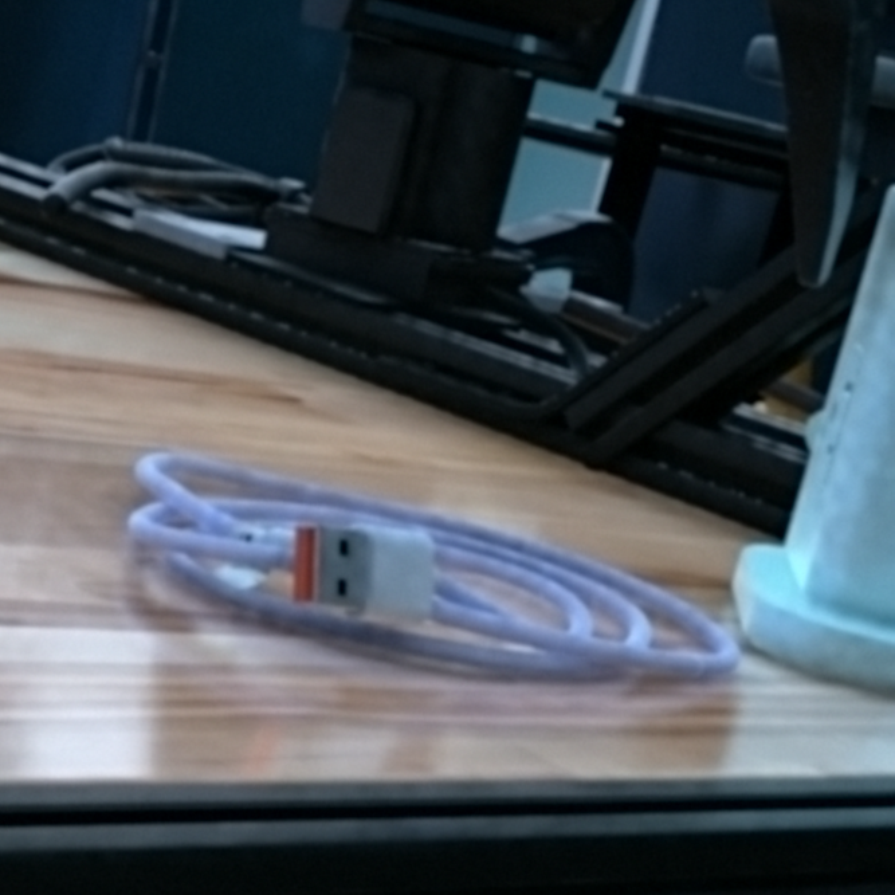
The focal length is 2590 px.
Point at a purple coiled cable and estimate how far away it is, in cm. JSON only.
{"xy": [354, 549], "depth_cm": 39.3}
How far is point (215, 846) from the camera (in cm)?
29.8
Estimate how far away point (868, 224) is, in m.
0.624
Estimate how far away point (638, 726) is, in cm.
40.4
